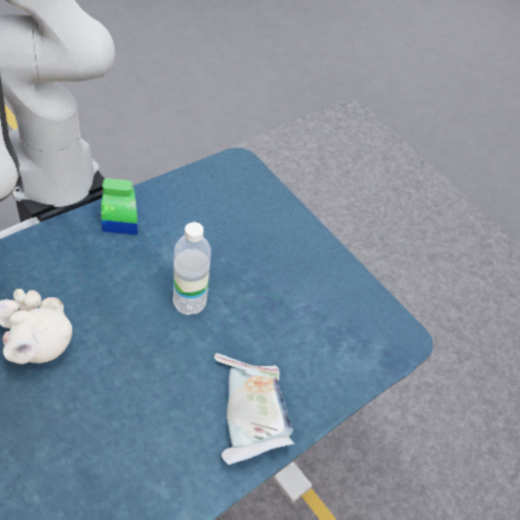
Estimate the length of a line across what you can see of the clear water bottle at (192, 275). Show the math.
Actual span ≈ 6.2 cm
Edge pixels: (174, 275), (209, 275)
Apparent span = 209 − 174 = 35 px
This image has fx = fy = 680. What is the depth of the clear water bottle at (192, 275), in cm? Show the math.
Depth = focal length × actual span / apparent span = 680 × 6.2 / 35 = 120.5 cm
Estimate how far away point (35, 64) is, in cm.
114.4
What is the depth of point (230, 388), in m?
1.21
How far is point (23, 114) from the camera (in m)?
1.23
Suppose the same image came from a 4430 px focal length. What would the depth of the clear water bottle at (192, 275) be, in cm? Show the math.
Depth = focal length × actual span / apparent span = 4430 × 6.2 / 35 = 784.7 cm
